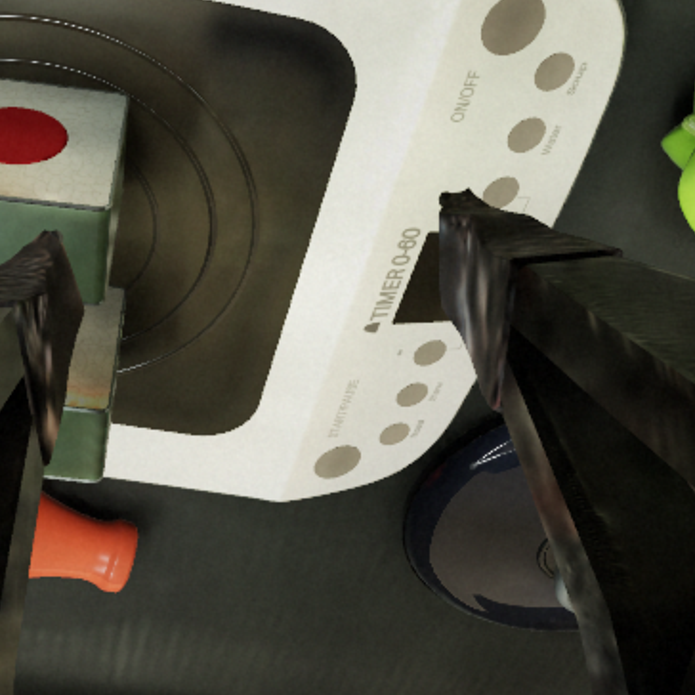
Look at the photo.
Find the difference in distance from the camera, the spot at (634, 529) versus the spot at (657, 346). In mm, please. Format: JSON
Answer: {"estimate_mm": 24}
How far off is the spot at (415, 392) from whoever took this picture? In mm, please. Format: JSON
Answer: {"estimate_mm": 272}
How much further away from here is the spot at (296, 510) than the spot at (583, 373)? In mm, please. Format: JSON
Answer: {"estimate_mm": 230}
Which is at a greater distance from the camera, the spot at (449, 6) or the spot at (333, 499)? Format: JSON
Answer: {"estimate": "spot at (333, 499)"}
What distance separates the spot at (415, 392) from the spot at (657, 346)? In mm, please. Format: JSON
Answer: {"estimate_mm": 174}
